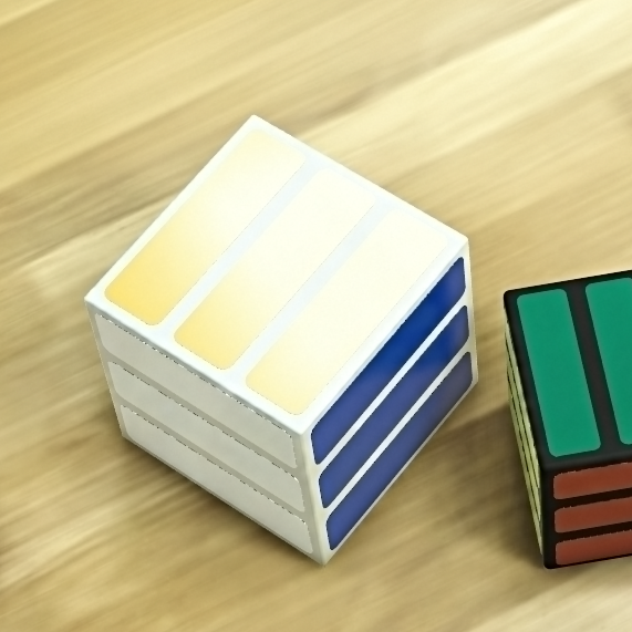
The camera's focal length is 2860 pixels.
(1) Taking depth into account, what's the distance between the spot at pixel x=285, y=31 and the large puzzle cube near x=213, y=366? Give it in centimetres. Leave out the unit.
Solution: 17.3
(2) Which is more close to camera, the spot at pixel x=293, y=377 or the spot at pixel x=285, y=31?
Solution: spot at pixel x=293, y=377
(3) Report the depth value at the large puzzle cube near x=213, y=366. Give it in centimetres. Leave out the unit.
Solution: 69.9
